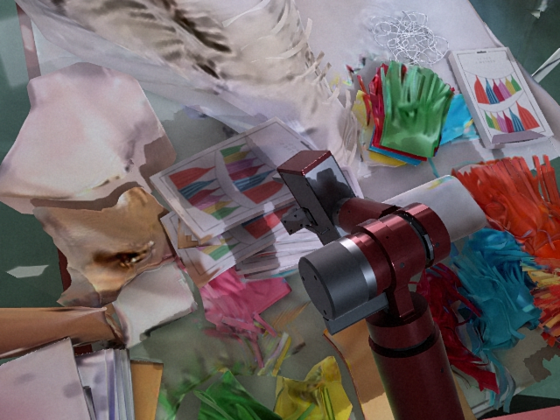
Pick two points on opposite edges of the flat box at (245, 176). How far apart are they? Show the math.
Actual size ≈ 25.8 cm
Edges: (173, 211), (312, 145)
Size in pixels = √((312 - 173)² + (211 - 145)²) = 154 px
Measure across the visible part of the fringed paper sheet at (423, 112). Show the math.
Actual size ≈ 14.5 cm
Edges: (386, 102), (446, 118)
Size in pixels = √((446 - 386)² + (118 - 102)²) = 62 px
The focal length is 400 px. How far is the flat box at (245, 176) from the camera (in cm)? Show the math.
Depth = focal length · actual size / size in pixels = 400 · 25.8 / 154 = 67.0 cm
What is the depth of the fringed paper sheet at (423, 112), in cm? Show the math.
Depth = focal length · actual size / size in pixels = 400 · 14.5 / 62 = 93.5 cm
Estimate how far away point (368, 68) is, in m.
0.954
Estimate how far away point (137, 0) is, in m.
0.862
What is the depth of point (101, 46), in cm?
80.8
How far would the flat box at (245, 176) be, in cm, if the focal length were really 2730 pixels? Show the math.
Depth = focal length · actual size / size in pixels = 2730 · 25.8 / 154 = 457.4 cm
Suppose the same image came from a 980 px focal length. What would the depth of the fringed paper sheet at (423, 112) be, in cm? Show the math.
Depth = focal length · actual size / size in pixels = 980 · 14.5 / 62 = 229.2 cm
